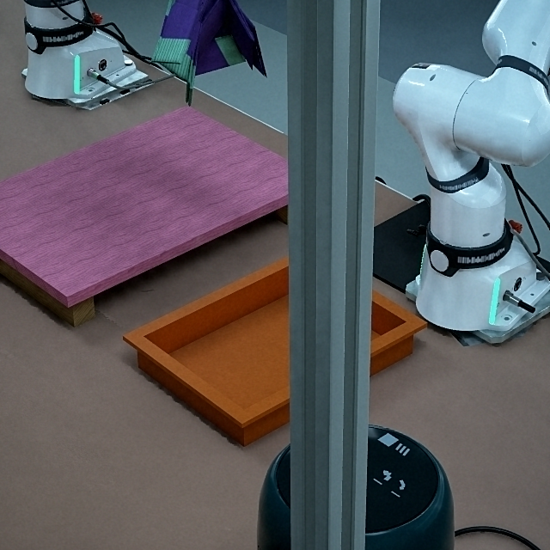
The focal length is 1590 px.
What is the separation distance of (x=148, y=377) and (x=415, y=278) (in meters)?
0.482

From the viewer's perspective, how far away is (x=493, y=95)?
2.223m

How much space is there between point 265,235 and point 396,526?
3.410ft

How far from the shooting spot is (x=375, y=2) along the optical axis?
3.029 feet

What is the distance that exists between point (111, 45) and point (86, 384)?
98.0 centimetres

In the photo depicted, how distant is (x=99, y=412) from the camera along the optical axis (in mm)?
2286

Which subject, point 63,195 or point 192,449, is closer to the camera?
point 192,449

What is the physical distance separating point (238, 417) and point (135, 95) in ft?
3.610

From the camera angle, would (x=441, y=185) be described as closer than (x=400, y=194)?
Yes

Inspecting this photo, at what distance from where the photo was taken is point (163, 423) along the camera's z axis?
226.5 centimetres

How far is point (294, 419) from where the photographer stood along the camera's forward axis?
3.613 ft

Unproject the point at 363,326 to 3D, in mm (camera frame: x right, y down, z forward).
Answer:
(59, 34, 1052)

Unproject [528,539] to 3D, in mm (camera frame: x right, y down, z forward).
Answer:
(328, 343, 2061)

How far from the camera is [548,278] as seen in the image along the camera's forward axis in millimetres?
2551

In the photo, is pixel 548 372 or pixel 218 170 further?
pixel 218 170

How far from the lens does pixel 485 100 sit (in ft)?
7.298

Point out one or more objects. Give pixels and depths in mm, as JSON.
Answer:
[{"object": "jogging trousers", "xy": [200, 28], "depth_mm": 2094}, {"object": "board", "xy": [195, 174], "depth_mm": 2698}, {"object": "air fryer power cord", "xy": [478, 528], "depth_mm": 2068}]

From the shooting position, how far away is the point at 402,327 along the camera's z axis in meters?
2.354
